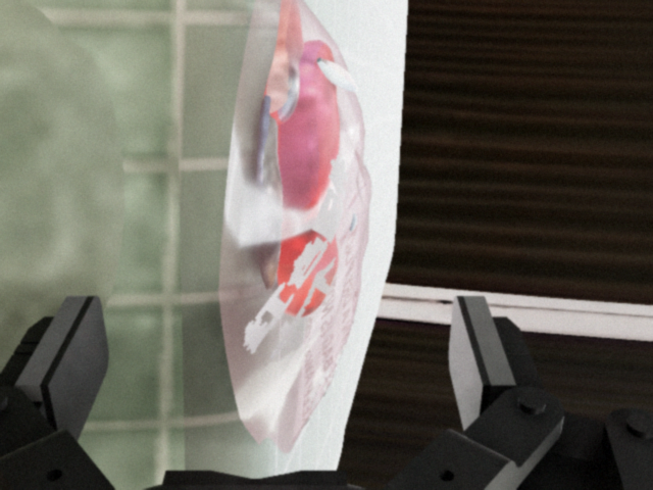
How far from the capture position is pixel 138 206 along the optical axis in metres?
0.206

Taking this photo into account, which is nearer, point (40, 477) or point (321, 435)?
point (40, 477)

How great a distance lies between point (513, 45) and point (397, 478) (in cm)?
117.7

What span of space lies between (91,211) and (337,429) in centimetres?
26.6

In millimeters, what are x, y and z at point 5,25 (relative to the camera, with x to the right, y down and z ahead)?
(-81, -56, 192)

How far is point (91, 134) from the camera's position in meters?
0.199

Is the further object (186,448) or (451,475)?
(186,448)

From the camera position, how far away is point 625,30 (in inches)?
46.46

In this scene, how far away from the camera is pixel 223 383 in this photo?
224 mm

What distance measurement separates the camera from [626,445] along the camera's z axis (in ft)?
0.434

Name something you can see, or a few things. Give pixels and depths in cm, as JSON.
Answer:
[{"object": "clear bag", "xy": [317, 249], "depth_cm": 20.2}]

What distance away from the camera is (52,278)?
20.5 cm

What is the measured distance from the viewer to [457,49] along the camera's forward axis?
1.215 meters

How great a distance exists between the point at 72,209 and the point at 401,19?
63.0 cm

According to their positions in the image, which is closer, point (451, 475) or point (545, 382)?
point (451, 475)

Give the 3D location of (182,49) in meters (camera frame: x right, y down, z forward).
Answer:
(-0.038, -0.051, 0.198)

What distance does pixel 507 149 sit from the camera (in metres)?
1.201

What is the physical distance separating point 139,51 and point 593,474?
0.146 metres
